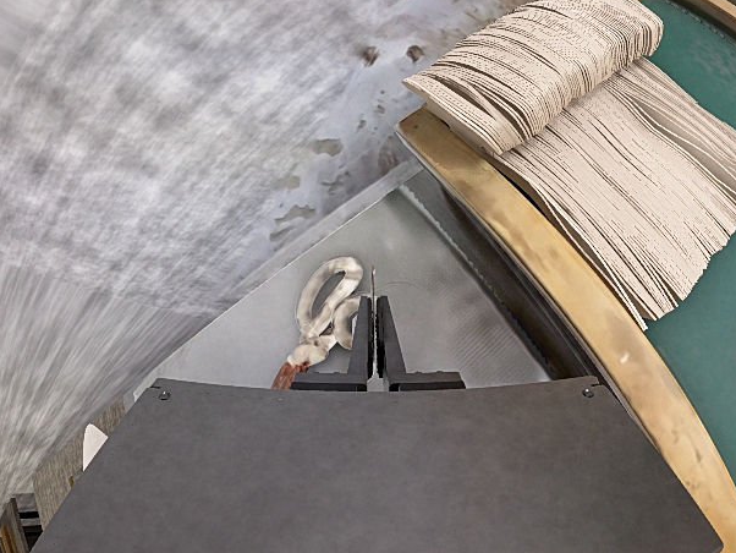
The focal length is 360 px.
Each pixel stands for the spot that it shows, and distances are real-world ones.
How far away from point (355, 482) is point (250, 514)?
2.7 cm

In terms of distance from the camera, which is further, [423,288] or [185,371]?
[185,371]

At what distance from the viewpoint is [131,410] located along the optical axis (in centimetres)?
9.3

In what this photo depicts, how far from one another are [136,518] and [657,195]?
30.5 centimetres

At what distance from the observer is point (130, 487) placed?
0.07 m

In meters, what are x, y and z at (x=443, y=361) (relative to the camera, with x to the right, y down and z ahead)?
(0.060, 0.069, 0.276)

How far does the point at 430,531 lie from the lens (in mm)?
62

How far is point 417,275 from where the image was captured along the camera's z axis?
306mm

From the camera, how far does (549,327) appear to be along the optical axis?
245 mm

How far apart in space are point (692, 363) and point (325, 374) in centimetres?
24.2

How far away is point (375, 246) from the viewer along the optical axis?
1.089 ft

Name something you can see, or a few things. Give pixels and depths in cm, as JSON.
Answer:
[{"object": "off-white looped handle", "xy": [309, 327], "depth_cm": 32.1}]

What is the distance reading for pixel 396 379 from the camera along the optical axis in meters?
0.12

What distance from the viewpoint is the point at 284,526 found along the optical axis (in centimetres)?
6.3

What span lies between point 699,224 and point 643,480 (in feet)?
0.67

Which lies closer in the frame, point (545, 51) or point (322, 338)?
point (545, 51)

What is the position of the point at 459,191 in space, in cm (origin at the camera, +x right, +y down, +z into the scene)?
(6.8, -6.3, 25.3)

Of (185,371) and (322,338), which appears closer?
(322,338)
